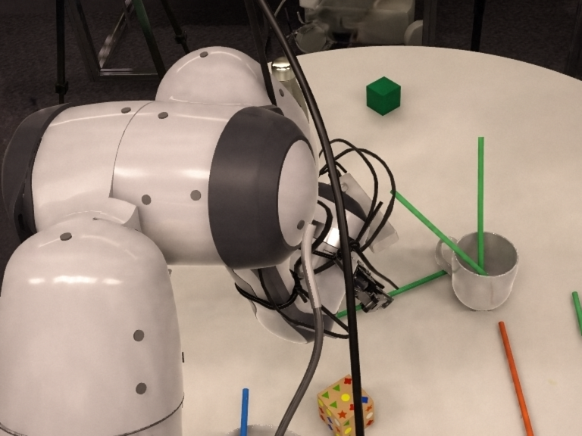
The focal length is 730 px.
Seen from the camera, the blue straw at pixel (245, 401) lies at a depth of 921 millimetres.
The picture puts the orange straw at pixel (527, 426) at a depth of 954 millimetres.
The distance from the blue straw at pixel (245, 401) to the green straw at pixel (405, 288) is 341 millimetres.
The green block at pixel (386, 88) appears at a camera distance of 1445 millimetres.
distance from the green block at pixel (386, 88) to the surface at (214, 278) is roughly 534 millimetres
Out of the green straw at pixel (405, 288) and the surface at (404, 185), the one further from the camera is the surface at (404, 185).
